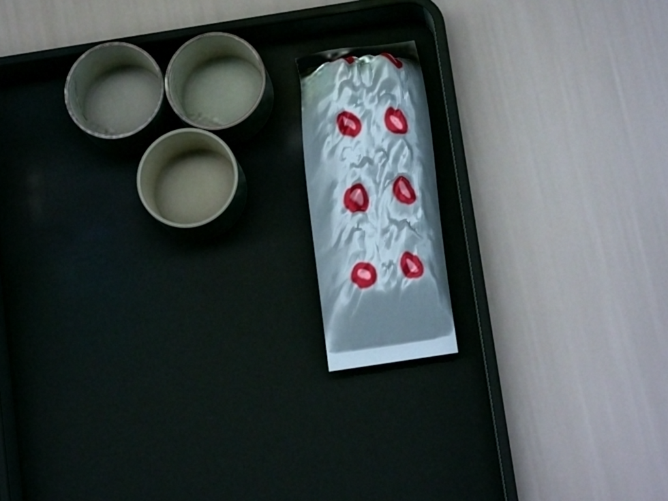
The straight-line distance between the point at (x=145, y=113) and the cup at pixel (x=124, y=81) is 2.3 centimeters.
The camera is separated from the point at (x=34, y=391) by 113.6 centimeters.
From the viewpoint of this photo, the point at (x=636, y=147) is 113.0 centimeters away.
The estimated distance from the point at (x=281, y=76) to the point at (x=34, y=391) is 22.8 centimeters.
